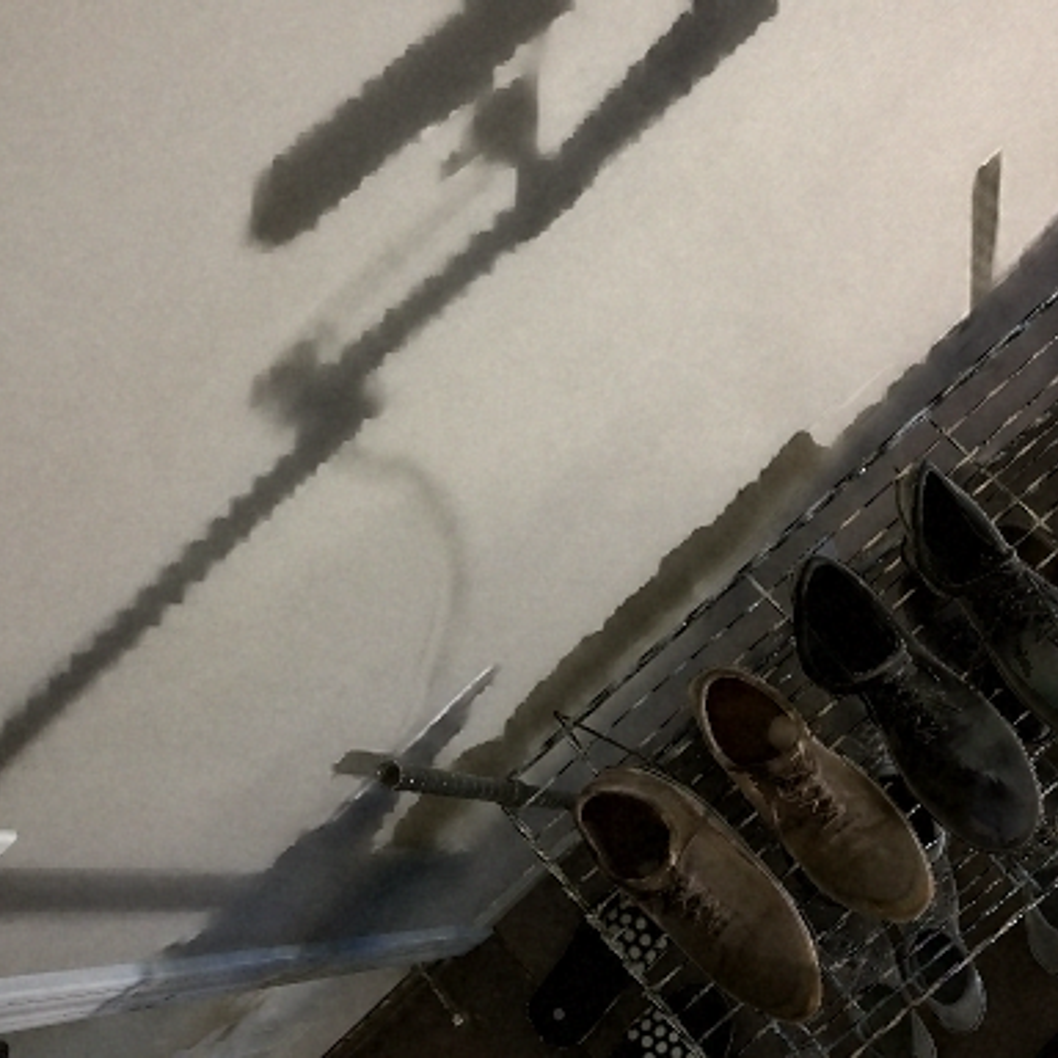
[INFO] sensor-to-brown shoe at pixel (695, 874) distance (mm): 1194
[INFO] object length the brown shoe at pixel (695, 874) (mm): 281
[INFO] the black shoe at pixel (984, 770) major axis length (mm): 295
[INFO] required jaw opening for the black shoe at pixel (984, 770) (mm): 89
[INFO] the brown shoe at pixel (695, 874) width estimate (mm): 114
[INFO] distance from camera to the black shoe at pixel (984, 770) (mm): 1145
